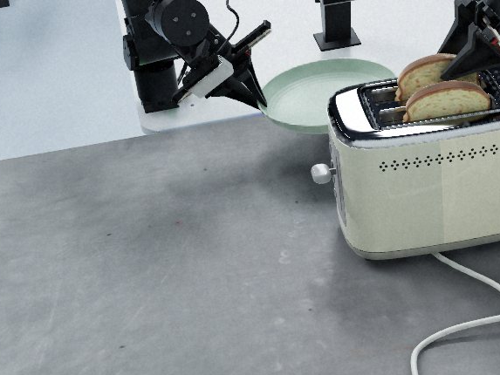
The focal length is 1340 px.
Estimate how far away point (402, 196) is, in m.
1.57
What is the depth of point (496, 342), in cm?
150.1
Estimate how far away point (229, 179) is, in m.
1.83
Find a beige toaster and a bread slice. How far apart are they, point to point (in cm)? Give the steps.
Beige toaster: at (423, 188), depth ~ 157.1 cm
Bread slice: at (420, 104), depth ~ 154.7 cm
Offset in the image plane ~ 9.7 cm
Depth offset = 157.1 - 154.7 = 2.4 cm
Total distance = sqrt(offset in the image plane**2 + depth offset**2) = sqrt(9.7**2 + 2.4**2) = 10.0 cm
